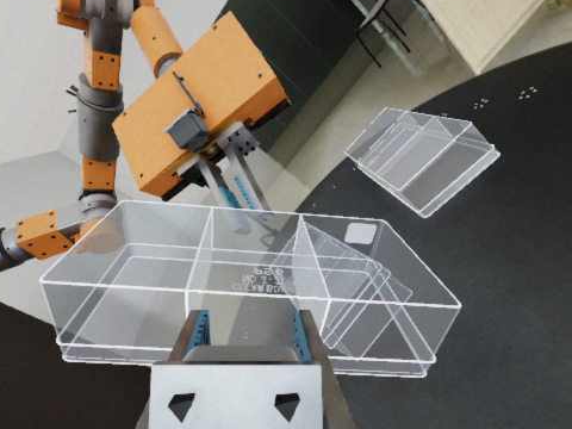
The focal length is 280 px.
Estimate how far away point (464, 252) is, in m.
0.274
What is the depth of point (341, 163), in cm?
61.4
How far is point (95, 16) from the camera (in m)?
0.296
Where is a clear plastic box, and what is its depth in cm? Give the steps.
Location: (138, 268)
Edges: (47, 269), (447, 289)
Apparent span = sqrt((447 - 47)**2 + (289 - 269)**2) = 400 px
Real span ~ 20.6 cm
Distance = focal length * real span / apparent span = 280 * 20.6 / 400 = 14.4 cm
